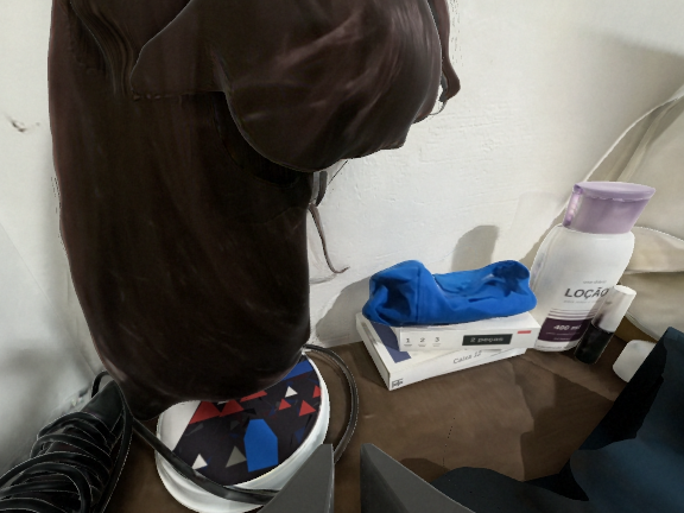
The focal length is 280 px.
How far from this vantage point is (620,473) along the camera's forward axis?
0.641 feet

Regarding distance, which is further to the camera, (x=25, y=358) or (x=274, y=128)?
(x=25, y=358)

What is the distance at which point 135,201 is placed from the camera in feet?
0.423

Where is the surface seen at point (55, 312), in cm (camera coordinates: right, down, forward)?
(-27.1, 5.3, 24.2)

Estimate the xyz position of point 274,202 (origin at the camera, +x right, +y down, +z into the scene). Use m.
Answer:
(-0.038, -0.030, 0.148)

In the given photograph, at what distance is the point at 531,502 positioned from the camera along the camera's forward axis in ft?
0.584

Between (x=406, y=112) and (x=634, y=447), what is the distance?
26.8cm

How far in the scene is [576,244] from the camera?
0.274m

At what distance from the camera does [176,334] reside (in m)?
0.158

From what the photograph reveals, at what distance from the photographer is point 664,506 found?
0.589 ft

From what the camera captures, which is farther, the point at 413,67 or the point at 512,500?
the point at 512,500

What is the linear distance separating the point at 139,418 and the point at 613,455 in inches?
13.06

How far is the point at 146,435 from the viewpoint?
0.203 meters

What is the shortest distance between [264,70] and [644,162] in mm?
450

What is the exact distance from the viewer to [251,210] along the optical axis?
0.467 ft

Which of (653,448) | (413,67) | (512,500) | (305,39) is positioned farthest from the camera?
(653,448)
